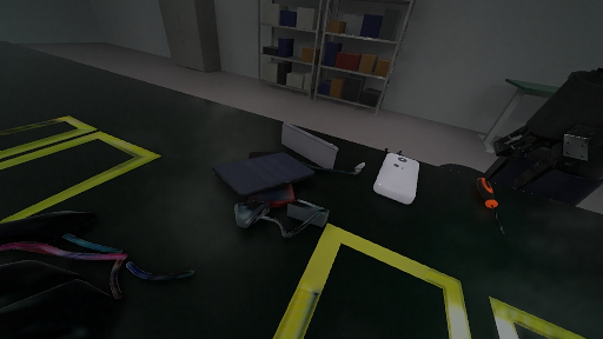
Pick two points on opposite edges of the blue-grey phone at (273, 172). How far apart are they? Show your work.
True span ~ 16.1 cm
Opposite edges: (223, 183), (306, 165)
Span in pixels = sqrt((306 - 223)**2 + (183 - 165)**2) = 85 px
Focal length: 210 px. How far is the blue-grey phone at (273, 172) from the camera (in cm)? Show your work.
Distance = focal length * true span / span in pixels = 210 * 16.1 / 85 = 39.8 cm
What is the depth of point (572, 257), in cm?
33.4
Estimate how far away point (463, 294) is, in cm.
26.5
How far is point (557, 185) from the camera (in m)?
0.503
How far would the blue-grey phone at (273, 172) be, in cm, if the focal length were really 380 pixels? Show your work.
Distance = focal length * true span / span in pixels = 380 * 16.1 / 85 = 72.0 cm
